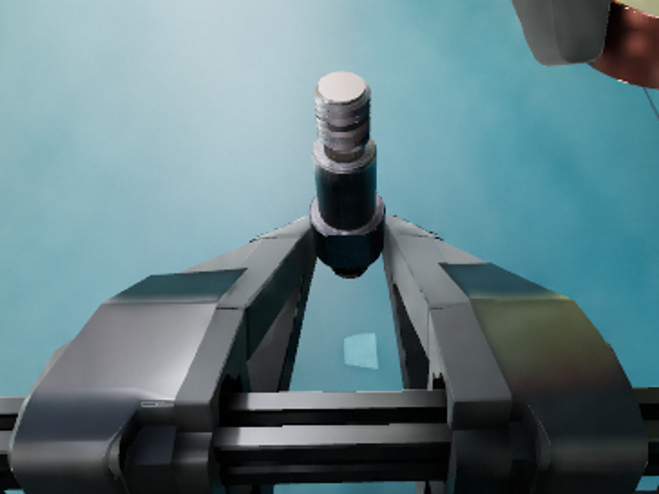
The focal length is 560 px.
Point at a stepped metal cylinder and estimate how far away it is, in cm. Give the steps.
Pixel: (350, 152)
Endpoints: (315, 175), (376, 175)
Size in pixels = 376 - 315 = 61 px
True size ≈ 1.4 cm
Distance = focal length × true size / size in pixels = 560 × 1.4 / 61 = 12.9 cm
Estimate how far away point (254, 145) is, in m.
0.265
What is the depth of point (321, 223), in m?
0.142
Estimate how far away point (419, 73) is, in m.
0.304
